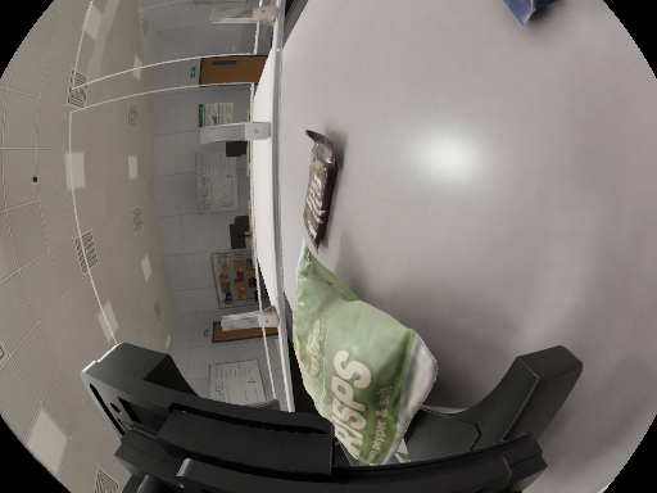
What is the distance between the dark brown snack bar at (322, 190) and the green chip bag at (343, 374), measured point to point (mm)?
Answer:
I'd say 181 millimeters.
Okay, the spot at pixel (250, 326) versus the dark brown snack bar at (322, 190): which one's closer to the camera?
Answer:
Pretty sure it's the dark brown snack bar at (322, 190).
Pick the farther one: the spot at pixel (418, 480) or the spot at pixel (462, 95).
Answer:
Looks like the spot at pixel (462, 95).
